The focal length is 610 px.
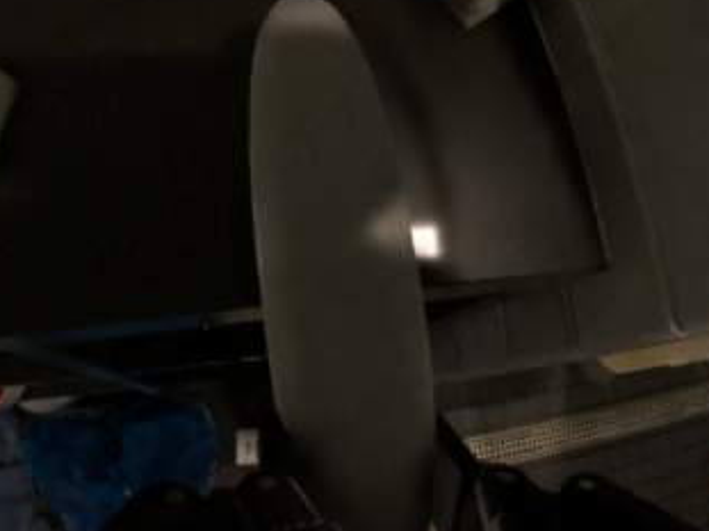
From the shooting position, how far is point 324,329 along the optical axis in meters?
0.148

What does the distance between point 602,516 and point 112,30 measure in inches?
9.88

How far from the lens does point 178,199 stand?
225 millimetres

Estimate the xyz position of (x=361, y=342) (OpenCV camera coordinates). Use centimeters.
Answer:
(0.2, 1.9, 14.9)

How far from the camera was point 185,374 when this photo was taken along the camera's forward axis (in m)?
0.724

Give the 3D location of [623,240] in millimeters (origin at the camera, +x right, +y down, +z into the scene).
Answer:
(116, -13, 247)

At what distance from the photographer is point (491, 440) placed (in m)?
1.170

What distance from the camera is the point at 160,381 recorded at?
71.5 cm

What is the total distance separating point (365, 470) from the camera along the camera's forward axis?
0.140m

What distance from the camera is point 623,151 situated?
24.0cm

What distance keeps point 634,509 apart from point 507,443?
1136mm

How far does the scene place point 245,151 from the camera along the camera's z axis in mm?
235

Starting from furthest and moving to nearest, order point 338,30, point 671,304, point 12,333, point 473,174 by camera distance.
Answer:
point 473,174, point 671,304, point 12,333, point 338,30

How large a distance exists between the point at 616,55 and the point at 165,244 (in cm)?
20.0

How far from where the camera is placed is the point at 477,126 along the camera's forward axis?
10.24 inches

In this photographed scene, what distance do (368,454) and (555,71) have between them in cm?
21.7

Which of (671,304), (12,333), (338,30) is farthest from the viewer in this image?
(671,304)

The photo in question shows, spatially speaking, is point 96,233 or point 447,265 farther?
point 447,265

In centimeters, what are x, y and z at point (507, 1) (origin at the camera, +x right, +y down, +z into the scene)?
(7.8, -13.2, 28.0)

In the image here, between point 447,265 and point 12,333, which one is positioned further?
point 447,265

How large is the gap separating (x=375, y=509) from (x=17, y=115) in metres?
0.205

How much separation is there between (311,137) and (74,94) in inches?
4.98
